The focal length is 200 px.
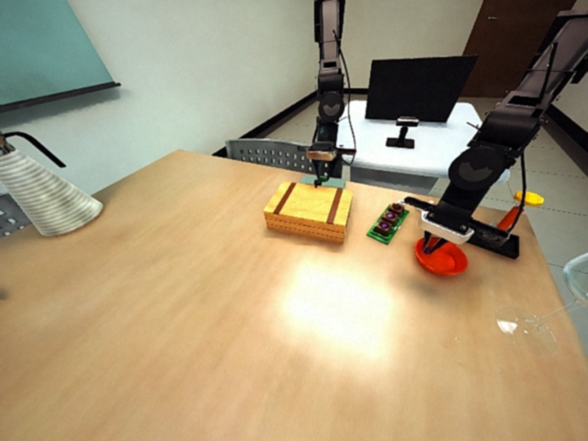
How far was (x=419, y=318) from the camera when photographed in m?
0.352

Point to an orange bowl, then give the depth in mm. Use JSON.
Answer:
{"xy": [438, 261], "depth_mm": 425}

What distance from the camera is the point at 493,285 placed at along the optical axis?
1.259ft

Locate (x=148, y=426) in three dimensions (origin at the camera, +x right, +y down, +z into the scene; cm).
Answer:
(-20.5, 29.0, 27.9)

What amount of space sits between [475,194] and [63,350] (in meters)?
0.782

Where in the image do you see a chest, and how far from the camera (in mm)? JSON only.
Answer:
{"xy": [289, 211], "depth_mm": 484}

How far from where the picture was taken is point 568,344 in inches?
12.17

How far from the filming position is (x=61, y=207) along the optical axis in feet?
1.865

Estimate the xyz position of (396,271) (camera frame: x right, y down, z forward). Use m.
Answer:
(0.217, 0.108, 0.421)

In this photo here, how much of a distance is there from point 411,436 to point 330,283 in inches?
8.98

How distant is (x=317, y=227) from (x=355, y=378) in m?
0.283

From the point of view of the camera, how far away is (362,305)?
0.376 m

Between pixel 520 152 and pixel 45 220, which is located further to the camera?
pixel 45 220

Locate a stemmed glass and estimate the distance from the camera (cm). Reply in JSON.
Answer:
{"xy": [522, 322], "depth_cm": 32.4}

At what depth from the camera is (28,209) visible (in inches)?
21.30

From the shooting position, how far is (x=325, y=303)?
38.4 centimetres

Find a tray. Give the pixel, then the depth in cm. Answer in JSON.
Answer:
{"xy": [379, 238], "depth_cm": 48.1}

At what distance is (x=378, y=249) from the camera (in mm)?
465

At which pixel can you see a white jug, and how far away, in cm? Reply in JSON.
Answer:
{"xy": [53, 195], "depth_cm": 55.5}

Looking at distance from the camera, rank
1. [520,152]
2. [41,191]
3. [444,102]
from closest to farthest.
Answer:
[520,152] < [41,191] < [444,102]

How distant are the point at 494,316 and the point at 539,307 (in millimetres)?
85

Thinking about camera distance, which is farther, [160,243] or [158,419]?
[160,243]
